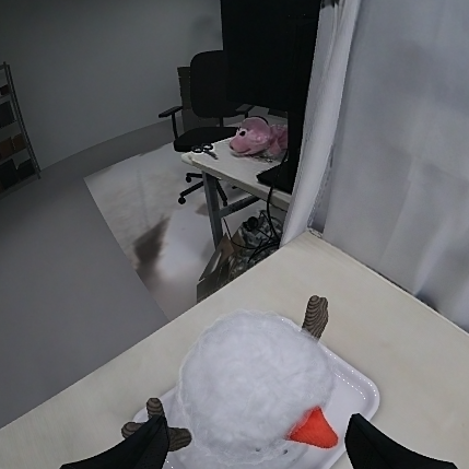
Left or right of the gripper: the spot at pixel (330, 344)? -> right
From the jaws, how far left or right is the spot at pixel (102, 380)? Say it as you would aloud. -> twenty-one centimetres left
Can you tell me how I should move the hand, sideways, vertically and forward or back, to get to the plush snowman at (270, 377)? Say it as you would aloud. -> one centimetre right, three centimetres up, one centimetre forward
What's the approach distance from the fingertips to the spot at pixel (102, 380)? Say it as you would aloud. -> seventeen centimetres
